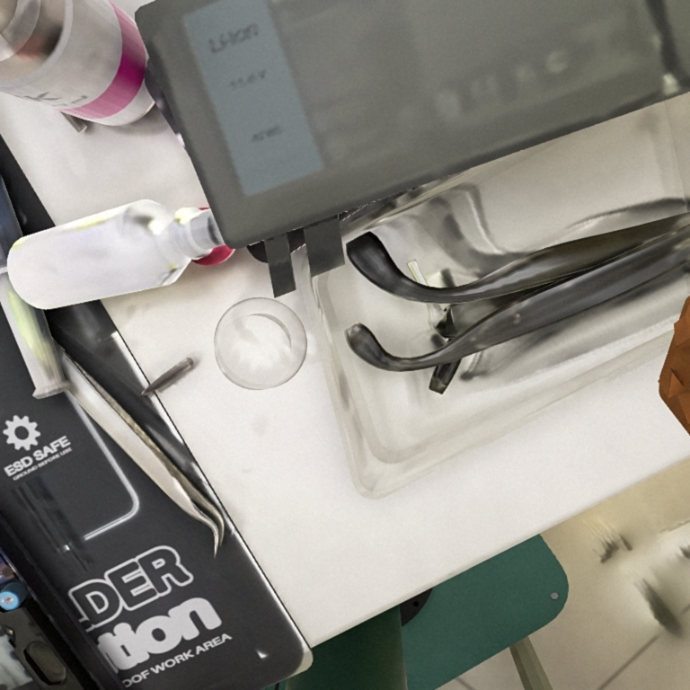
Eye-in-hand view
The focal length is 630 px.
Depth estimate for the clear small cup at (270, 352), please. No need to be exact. ~26 centimetres
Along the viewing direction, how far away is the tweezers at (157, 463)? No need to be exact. ~26 centimetres
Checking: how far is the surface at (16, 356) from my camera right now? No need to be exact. ~26 centimetres
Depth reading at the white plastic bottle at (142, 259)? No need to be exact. ~20 centimetres
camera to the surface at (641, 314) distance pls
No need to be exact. ~25 centimetres
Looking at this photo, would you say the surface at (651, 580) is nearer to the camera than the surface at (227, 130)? No
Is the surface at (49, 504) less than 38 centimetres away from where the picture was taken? Yes
